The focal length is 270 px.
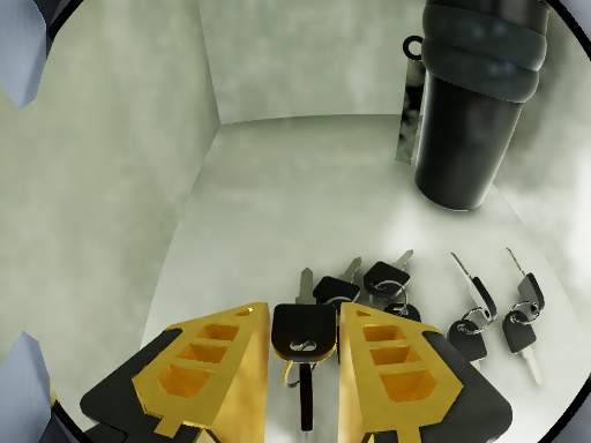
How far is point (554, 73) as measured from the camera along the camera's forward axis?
107 millimetres

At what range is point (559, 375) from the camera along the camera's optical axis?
8.4cm

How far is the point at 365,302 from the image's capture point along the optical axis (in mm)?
142

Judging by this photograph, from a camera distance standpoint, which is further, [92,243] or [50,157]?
[92,243]

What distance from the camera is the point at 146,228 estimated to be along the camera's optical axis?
0.151 meters

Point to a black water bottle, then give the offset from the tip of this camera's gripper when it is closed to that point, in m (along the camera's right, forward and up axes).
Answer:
(481, 46), offset (0.096, 0.004, 0.126)

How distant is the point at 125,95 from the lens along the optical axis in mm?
124

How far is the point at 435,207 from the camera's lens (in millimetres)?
193

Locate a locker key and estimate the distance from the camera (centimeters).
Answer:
(314, 320), 8.9 centimeters

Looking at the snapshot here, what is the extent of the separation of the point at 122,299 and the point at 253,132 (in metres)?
0.242

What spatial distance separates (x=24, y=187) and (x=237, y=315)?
90 mm

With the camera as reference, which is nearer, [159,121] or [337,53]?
[159,121]

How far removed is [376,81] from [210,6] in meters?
0.220

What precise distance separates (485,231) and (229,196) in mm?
208

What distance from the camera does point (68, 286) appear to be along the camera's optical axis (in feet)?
0.266

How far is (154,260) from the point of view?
0.517ft

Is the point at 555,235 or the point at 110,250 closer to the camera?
the point at 110,250

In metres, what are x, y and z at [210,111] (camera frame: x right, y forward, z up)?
(-0.100, 0.288, 0.130)

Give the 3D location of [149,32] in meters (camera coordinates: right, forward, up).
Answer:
(-0.103, 0.138, 0.133)
